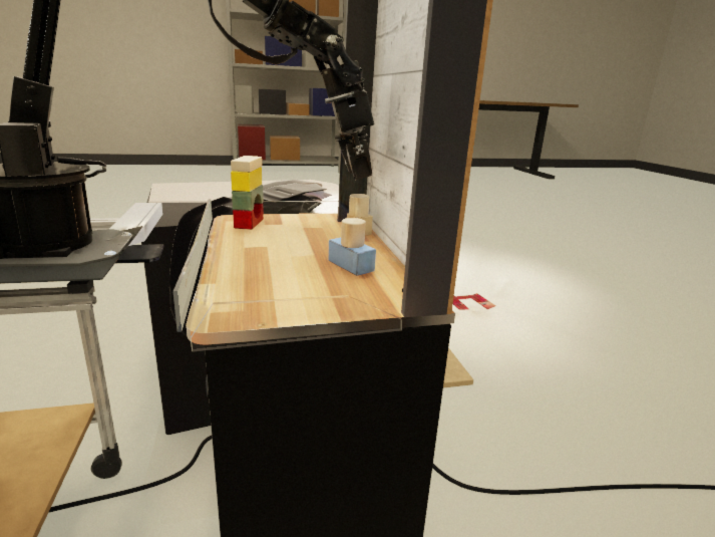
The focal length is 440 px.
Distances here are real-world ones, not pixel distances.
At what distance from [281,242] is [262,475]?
0.297m

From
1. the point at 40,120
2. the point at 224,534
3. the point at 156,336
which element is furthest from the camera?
the point at 156,336

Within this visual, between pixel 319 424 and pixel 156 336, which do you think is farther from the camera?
pixel 156 336

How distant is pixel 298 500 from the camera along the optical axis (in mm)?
486

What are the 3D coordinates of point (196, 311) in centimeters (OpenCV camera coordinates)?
(-15.5, 4.1, 42.0)

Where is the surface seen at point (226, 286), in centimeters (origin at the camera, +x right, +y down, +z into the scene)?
(-14.3, 1.9, 47.6)

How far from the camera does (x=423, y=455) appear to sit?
504 millimetres

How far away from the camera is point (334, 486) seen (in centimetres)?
49.0

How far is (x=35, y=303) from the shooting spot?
459 mm

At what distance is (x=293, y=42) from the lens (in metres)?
0.546

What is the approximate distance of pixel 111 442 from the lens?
2.795 ft

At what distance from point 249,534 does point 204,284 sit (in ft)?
0.905

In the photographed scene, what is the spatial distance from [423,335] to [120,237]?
37.7 cm

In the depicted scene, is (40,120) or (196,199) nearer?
(40,120)

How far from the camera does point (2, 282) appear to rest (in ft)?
1.304

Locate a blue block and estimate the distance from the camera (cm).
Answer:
(343, 258), 53.3 cm

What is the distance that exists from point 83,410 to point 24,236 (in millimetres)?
508

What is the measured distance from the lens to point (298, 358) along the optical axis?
41.9cm
